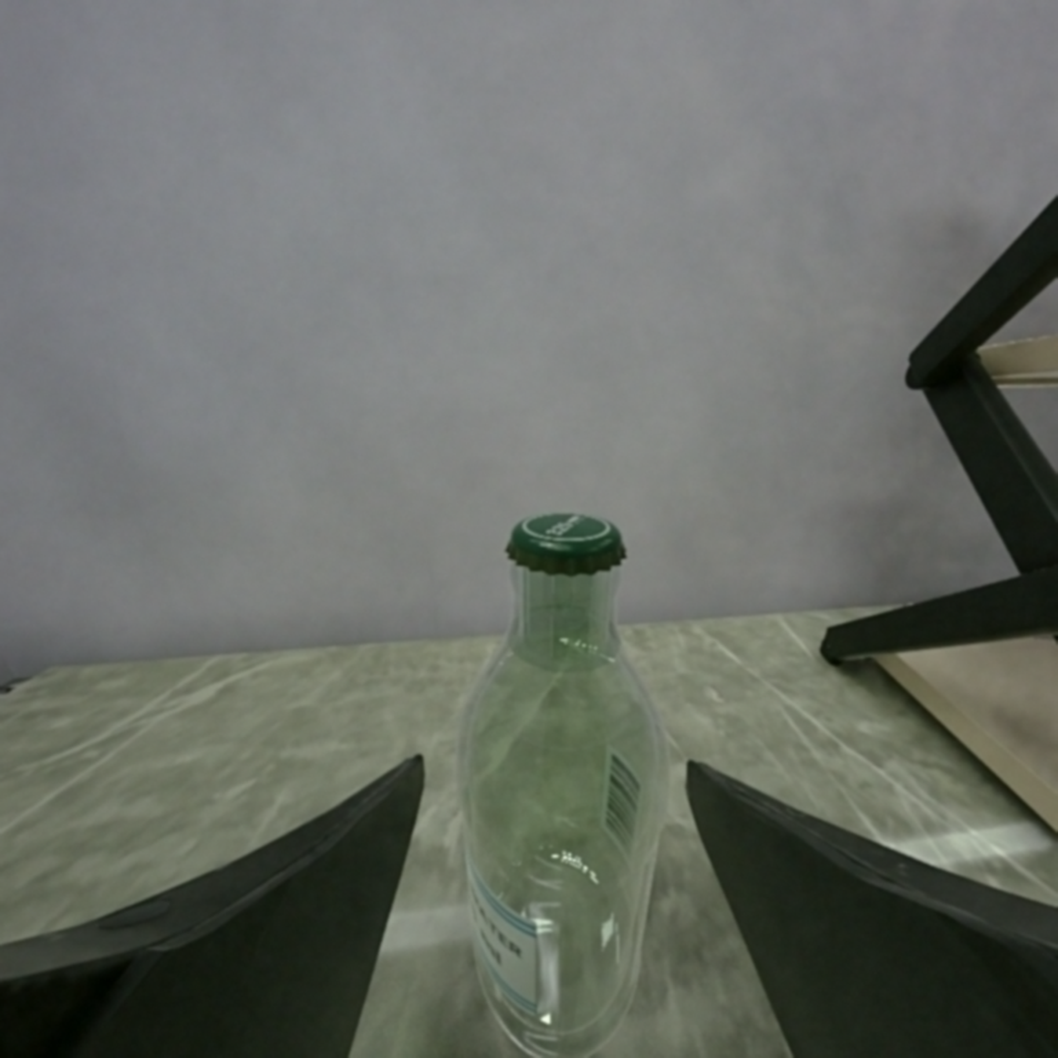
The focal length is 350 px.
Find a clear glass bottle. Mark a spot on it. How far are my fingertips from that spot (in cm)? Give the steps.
Where the fingertips would meet: at (552, 757), depth ≈ 10.8 cm
Clear glass bottle: at (579, 802), depth ≈ 7.5 cm
Ahead = object depth - fingertip depth = 7.5 - 10.8 = -3.3 cm
Right of the fingertips ≈ 0.3 cm
Down from the fingertips ≈ -1.2 cm
Straight-line distance = sqrt(ahead^2 + right^2 + down^2) = sqrt((-3.3)^2 + 0.3^2 + (-1.2)^2) = 3.5 cm
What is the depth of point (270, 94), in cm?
19.5
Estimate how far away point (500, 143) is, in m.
0.214
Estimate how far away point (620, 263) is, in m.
0.242
